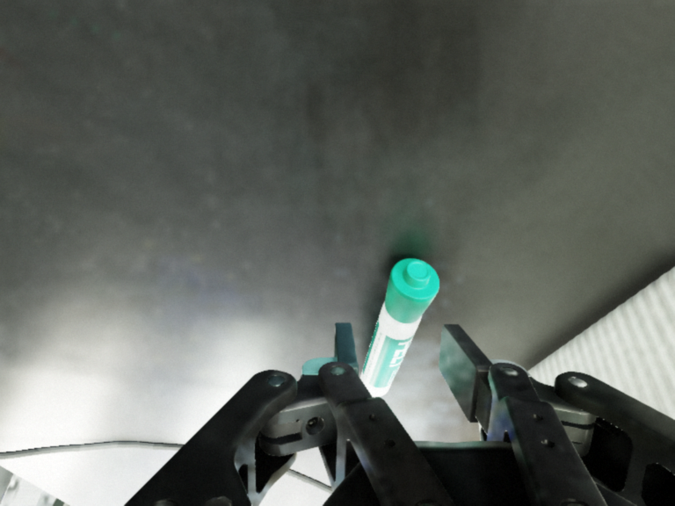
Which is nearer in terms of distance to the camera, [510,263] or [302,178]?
[302,178]

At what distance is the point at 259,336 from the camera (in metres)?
0.213

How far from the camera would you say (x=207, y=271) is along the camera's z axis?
0.538 feet

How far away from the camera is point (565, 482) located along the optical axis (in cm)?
7.5

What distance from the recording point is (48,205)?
0.435 feet

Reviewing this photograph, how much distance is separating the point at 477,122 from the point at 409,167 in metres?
0.023

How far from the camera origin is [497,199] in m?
0.129

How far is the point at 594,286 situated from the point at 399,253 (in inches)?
3.58

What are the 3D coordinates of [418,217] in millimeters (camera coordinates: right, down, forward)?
(28, -12, 136)

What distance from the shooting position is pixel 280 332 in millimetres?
209

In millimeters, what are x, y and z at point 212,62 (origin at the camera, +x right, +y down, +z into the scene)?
(-30, -45, 94)

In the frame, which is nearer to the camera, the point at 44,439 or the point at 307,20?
the point at 307,20

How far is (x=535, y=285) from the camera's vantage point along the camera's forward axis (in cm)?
17.0

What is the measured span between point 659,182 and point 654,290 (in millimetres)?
57

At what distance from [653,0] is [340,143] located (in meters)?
0.075

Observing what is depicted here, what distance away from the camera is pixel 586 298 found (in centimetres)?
17.9

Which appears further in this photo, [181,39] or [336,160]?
[336,160]

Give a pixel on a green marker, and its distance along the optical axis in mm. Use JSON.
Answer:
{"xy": [381, 346], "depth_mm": 183}
